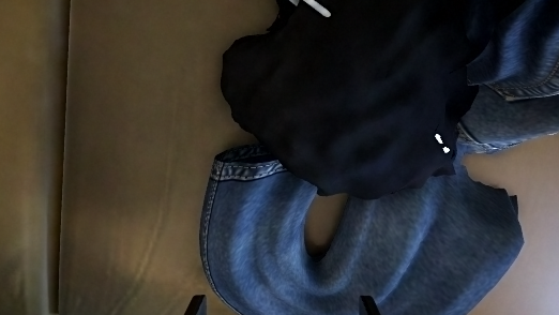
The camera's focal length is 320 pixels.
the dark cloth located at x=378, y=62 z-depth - 19.1 cm
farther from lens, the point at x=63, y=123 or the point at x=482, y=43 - the point at x=63, y=123
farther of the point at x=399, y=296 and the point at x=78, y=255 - the point at x=78, y=255
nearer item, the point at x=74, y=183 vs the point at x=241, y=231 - the point at x=241, y=231
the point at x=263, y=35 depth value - 26.1 cm
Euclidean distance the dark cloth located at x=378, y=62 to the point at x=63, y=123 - 30.8 cm
